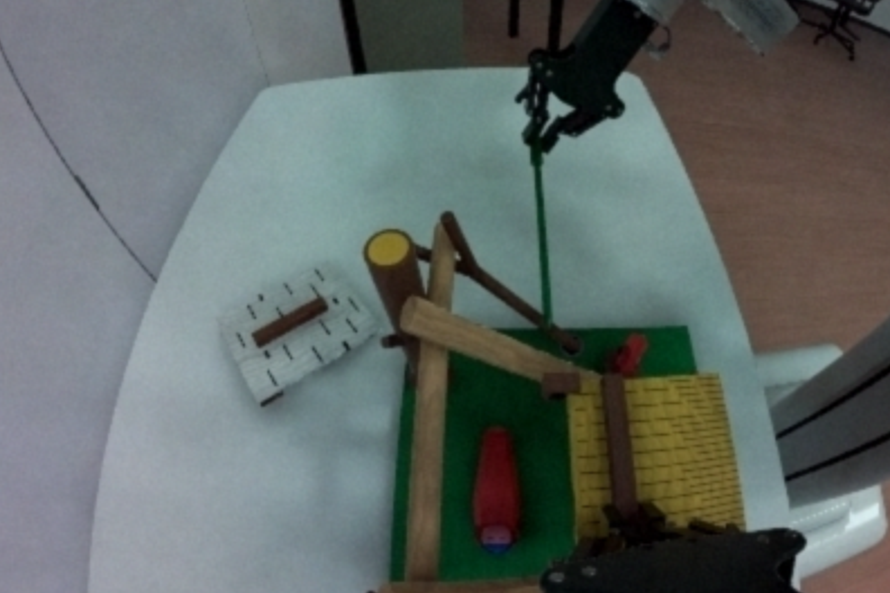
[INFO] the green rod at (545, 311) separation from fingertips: 13.7 cm
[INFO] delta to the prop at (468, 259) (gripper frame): 7.4 cm left, 13.1 cm up, 5.9 cm forward
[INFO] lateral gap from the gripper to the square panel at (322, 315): 20.6 cm left
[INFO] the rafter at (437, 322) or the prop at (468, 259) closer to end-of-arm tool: The rafter
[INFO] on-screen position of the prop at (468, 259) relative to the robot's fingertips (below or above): Above
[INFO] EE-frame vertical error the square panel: 10.3 cm up
